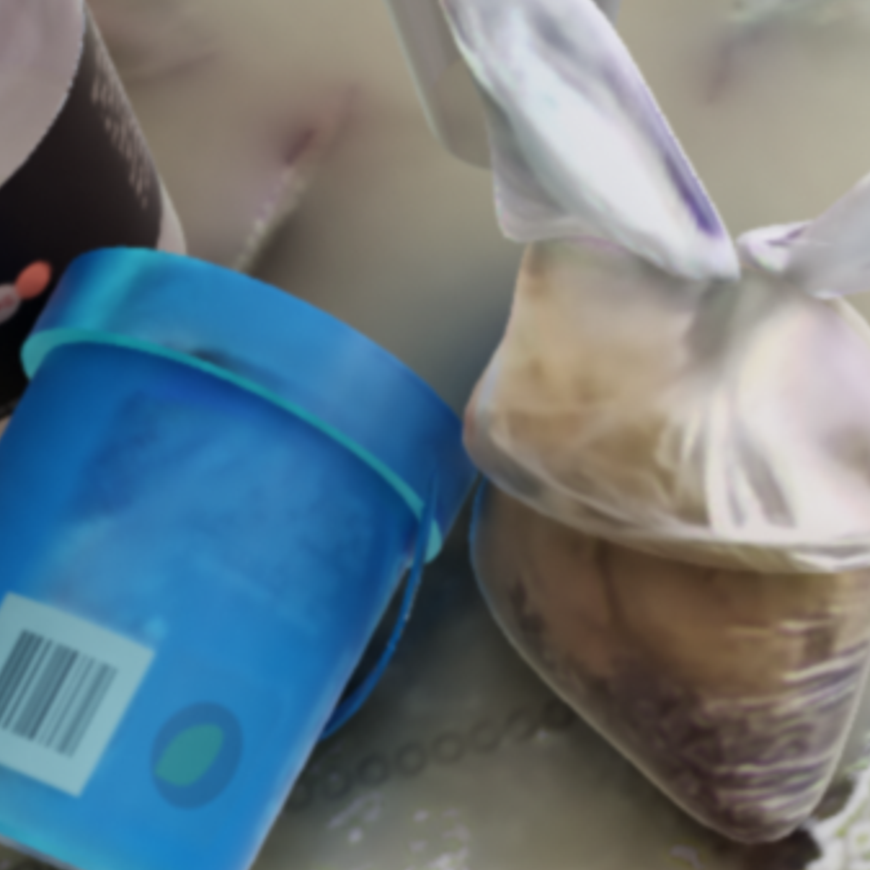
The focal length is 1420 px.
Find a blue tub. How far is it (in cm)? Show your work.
Pixel: (225, 409)
Opposite edges: (38, 859), (301, 301)
Apparent size = √((301 - 38)² + (859 - 301)²) = 617 px
Real size ≈ 12.6 cm
Distance from the camera = focal length · real size / apparent size = 1420 · 12.6 / 617 = 29.0 cm
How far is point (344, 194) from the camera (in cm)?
46.9
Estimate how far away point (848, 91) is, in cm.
48.7
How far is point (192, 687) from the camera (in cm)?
29.5
